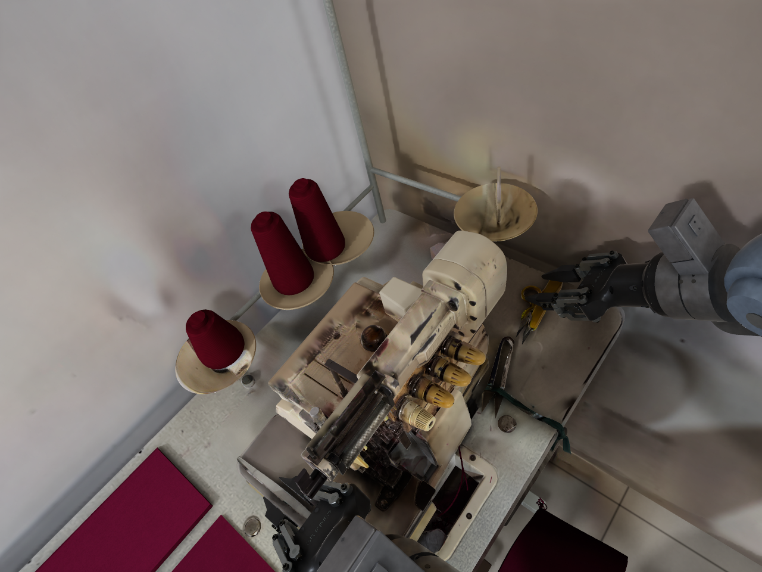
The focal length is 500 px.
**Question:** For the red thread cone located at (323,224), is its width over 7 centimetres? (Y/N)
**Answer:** N

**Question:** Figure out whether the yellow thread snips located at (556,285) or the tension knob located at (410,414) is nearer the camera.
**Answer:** the tension knob

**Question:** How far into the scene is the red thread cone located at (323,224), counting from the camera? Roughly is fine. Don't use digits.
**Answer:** sixty-six centimetres

